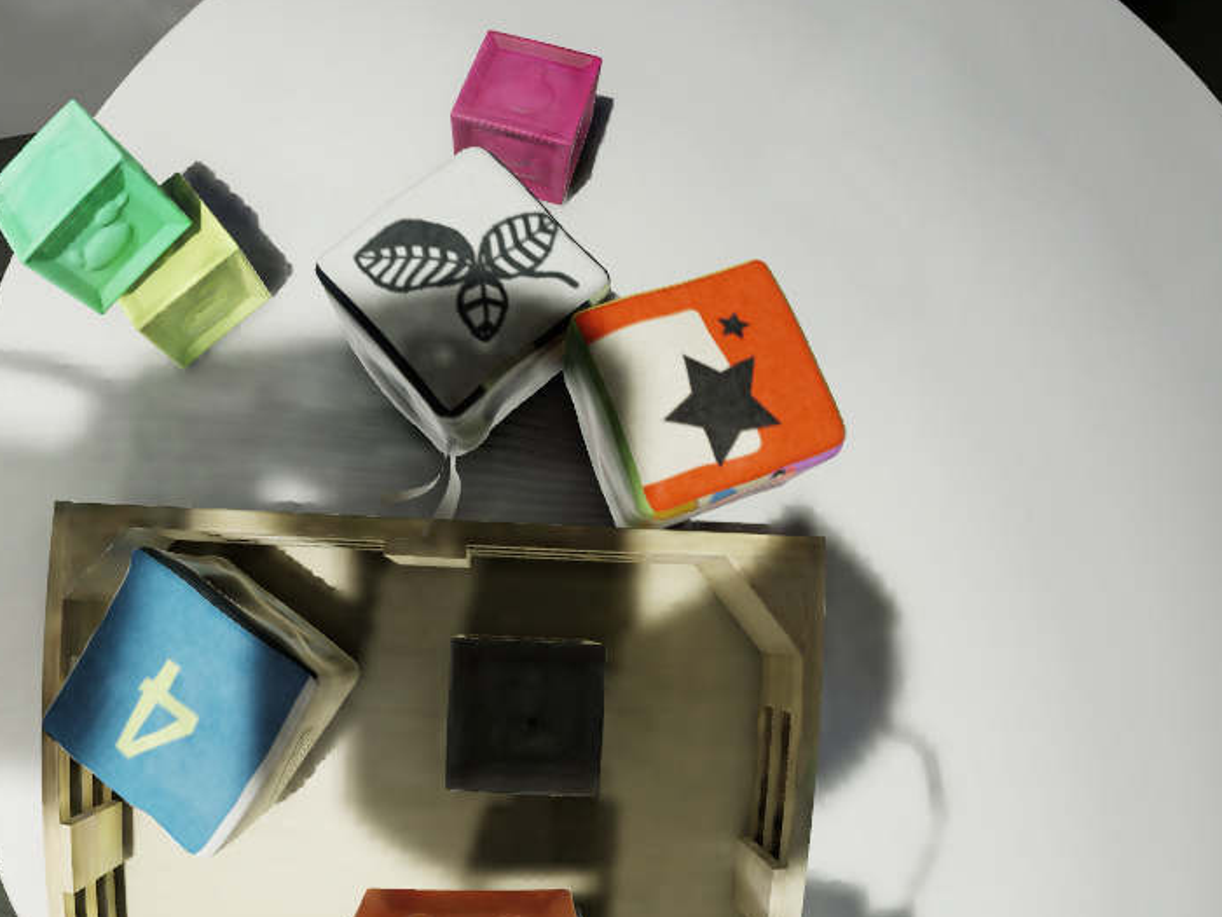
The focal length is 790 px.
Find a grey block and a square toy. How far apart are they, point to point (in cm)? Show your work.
Grey block: at (507, 711), depth ≈ 27.0 cm
Square toy: at (219, 683), depth ≈ 24.1 cm
Offset across the image ≈ 9.5 cm
Depth offset = 27.0 - 24.1 = 2.9 cm
Straight-line distance = √(offset across the image² + depth offset²) = √(9.5² + 2.9²) = 9.9 cm
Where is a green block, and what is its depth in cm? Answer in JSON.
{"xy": [102, 210], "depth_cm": 24.9}
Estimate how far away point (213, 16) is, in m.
0.366
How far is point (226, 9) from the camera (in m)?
0.367
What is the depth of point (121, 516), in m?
0.277
